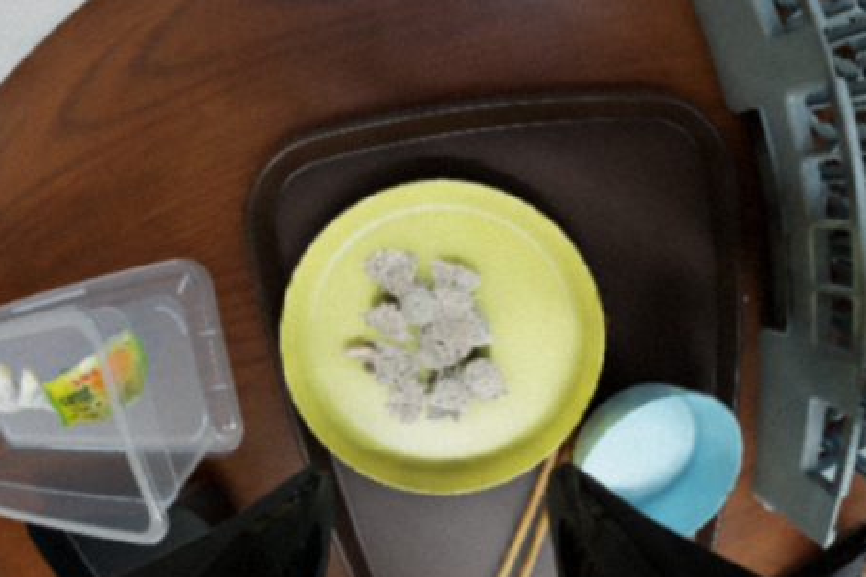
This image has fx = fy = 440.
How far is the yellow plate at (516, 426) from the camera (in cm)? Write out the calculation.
Physical size ≈ 18.8 cm
Edges: (280, 337), (603, 337)
Apparent size = 603 - 280 = 323 px
Distance from the camera = focal length × physical size / apparent size = 440 × 18.8 / 323 = 25.6 cm
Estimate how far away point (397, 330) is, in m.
0.245
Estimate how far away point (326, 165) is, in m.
0.230
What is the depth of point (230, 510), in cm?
29.1
